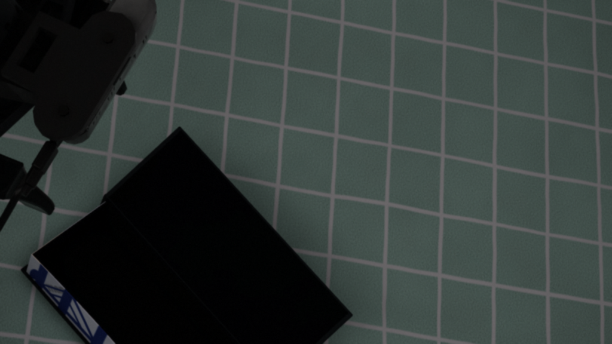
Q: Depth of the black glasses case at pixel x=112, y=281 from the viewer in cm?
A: 126
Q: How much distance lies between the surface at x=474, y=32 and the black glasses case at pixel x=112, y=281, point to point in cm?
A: 35
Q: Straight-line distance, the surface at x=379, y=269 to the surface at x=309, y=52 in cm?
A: 17
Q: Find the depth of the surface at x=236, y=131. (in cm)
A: 134
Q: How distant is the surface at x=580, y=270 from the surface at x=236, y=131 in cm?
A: 26
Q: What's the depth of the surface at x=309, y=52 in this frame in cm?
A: 139
